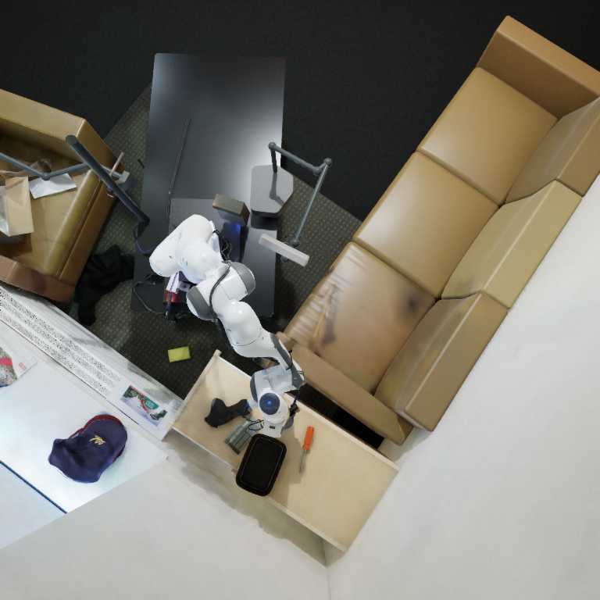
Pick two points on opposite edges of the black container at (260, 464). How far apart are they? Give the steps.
True size ~ 15.2 cm
Edge pixels: (243, 457), (278, 471)
Apparent size = sqrt((278 - 243)**2 + (471 - 457)**2) = 38 px
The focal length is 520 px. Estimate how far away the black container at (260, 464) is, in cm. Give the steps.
Distance = focal length * true size / apparent size = 520 * 15.2 / 38 = 208.0 cm
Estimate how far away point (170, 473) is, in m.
1.926
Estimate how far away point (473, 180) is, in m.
2.590
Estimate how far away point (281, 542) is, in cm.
204.1
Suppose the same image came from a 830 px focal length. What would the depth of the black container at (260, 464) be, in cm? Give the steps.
Distance = focal length * true size / apparent size = 830 * 15.2 / 38 = 332.0 cm
